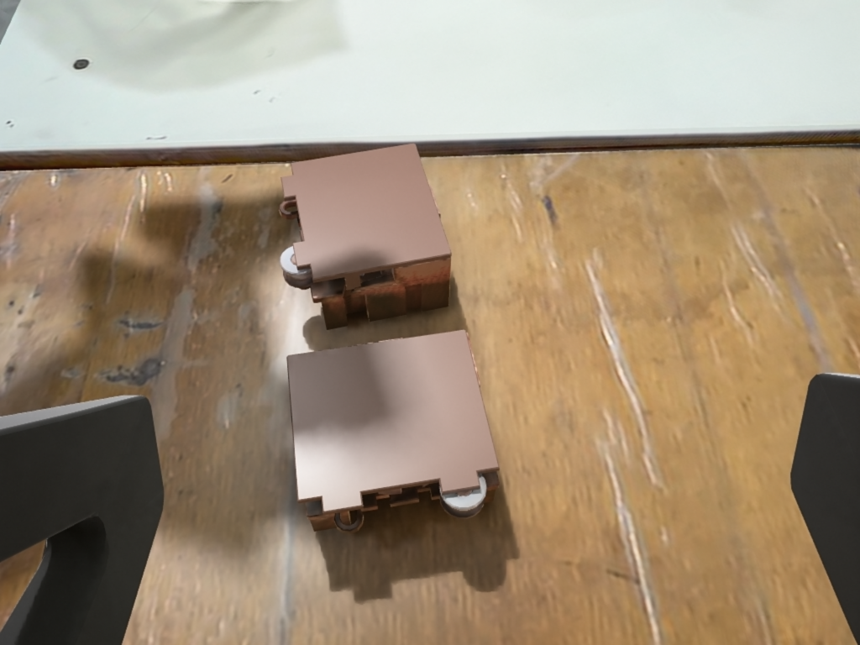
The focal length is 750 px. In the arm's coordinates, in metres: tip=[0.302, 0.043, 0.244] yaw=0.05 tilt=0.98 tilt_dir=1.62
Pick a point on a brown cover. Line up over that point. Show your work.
Brown cover: at (340, 212)
Going straight down, the gripper lands: below the image
Error right in the image ~ -0.037 m
Error up in the image ~ 0.147 m
Image right, in the arm's axes = (cos(yaw), sin(yaw)) = (cos(0.05), sin(0.05)) = (0.999, 0.050)
Image up, in the arm's axes = (-sin(yaw), cos(yaw)) = (-0.050, 0.999)
Move = error right * image right + error up * image up = -0.037 * (0.999, 0.050) + 0.147 * (-0.050, 0.999) = (-0.044, 0.145) m
Goal = tip + move = (0.302, 0.043) + (-0.044, 0.145) = (0.258, 0.188) m
Distance to move = sqrt((-0.044)**2 + 0.145**2) = 0.152 m
Lined up before moving (within 0.02 m)? 0.152 >= 0.02, so no
